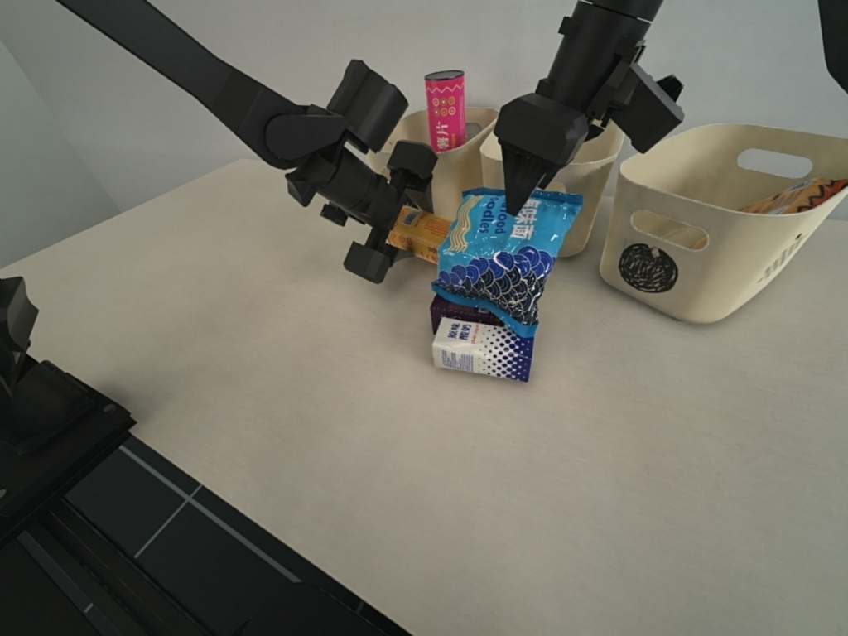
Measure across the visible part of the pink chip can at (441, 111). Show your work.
Physical span: about 6.6 cm
Endpoints: (427, 113), (465, 109)
Span in pixels = sqrt((465 - 427)^2 + (113 - 109)^2) = 38 px
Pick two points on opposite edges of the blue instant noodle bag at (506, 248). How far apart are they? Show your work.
Physical span: about 12.9 cm
Endpoints: (449, 228), (553, 266)
Span in pixels = sqrt((553 - 449)^2 + (266 - 228)^2) = 111 px
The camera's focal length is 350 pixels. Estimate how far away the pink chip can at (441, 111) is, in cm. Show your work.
Distance from the camera = focal length * physical span / span in pixels = 350 * 6.6 / 38 = 60.8 cm
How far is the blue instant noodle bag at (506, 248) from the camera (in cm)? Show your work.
Distance from the camera = focal length * physical span / span in pixels = 350 * 12.9 / 111 = 40.7 cm
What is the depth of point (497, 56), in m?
0.62
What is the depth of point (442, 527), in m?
0.28
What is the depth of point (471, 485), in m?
0.31
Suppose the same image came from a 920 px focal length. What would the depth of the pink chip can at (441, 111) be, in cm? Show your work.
Distance from the camera = focal length * physical span / span in pixels = 920 * 6.6 / 38 = 159.8 cm
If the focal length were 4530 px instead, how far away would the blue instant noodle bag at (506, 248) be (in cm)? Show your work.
Distance from the camera = focal length * physical span / span in pixels = 4530 * 12.9 / 111 = 526.5 cm
